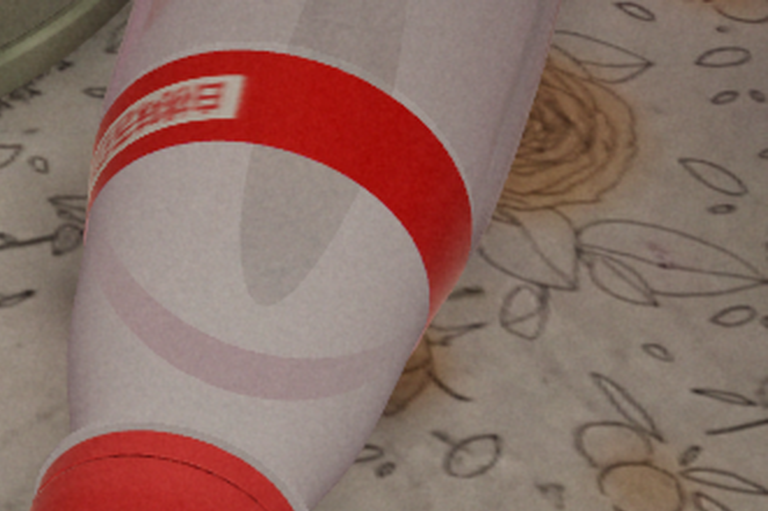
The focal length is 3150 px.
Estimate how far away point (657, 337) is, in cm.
41.8
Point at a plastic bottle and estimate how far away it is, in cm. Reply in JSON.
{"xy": [223, 200], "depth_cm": 36.0}
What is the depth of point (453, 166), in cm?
37.5
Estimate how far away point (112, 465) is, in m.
0.336
